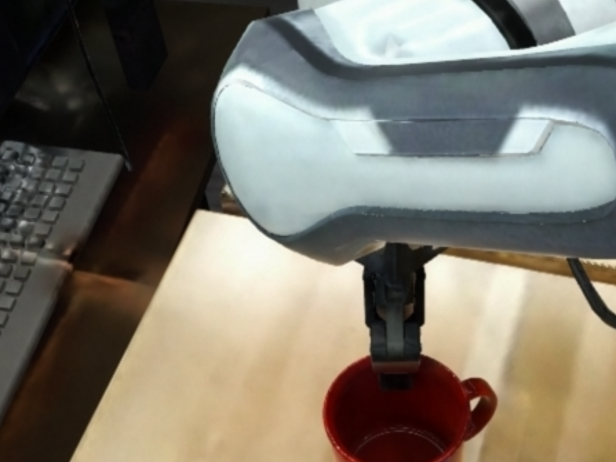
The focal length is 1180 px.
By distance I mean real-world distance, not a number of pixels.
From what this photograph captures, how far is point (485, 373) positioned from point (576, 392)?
2.63 inches

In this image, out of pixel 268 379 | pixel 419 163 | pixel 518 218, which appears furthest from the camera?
pixel 268 379

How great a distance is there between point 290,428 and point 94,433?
0.465ft

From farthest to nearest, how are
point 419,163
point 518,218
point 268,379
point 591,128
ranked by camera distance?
point 268,379
point 419,163
point 518,218
point 591,128

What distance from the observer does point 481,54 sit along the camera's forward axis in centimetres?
36.6

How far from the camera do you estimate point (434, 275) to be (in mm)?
924

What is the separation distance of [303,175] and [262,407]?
45.4 centimetres

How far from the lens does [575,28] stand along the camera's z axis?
46.3 cm

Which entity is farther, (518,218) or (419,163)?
(419,163)

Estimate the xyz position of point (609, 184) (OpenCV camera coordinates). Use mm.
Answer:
(81, -13, 317)

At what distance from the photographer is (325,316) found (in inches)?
35.66

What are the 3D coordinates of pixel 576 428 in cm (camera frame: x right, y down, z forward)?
(18.9, 13.8, 81.9)

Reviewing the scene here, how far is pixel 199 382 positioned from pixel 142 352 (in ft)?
0.179

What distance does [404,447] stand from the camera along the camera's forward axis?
0.771 meters

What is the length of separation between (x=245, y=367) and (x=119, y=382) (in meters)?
0.095

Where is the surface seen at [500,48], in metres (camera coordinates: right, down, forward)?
(0.073, -0.069, 0.450)

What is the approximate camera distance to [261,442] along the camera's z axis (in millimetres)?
835

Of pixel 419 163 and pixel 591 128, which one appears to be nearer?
pixel 591 128

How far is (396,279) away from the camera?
2.085ft

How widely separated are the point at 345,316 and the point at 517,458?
17.7 cm

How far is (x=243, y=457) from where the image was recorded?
0.828m

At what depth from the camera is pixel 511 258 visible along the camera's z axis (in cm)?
94.1

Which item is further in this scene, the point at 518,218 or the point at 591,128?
the point at 518,218
